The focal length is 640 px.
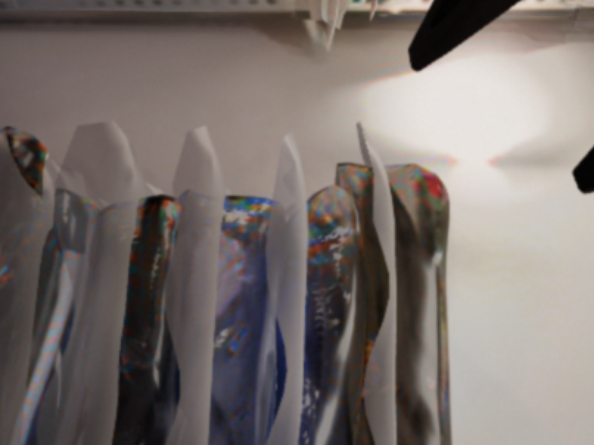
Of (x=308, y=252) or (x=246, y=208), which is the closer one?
(x=308, y=252)

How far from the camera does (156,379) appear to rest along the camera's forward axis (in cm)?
29.2

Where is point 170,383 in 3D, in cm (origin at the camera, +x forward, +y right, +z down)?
(30.0, -6.0, 7.6)

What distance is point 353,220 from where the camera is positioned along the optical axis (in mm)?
305

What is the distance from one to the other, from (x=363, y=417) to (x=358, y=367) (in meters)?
0.02

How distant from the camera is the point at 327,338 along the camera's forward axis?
0.28 meters

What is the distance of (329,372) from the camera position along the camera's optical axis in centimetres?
28.1

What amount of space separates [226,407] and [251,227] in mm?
92

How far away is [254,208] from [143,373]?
0.316 ft

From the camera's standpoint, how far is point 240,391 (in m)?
0.32

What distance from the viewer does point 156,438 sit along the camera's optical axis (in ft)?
0.97

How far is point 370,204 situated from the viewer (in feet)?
1.01

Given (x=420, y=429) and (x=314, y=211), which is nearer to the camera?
(x=420, y=429)

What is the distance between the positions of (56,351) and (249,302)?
0.10m

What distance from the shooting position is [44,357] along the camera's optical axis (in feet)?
1.00

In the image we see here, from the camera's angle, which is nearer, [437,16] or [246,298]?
[437,16]

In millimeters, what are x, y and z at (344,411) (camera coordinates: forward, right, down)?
(281, 21, 83)
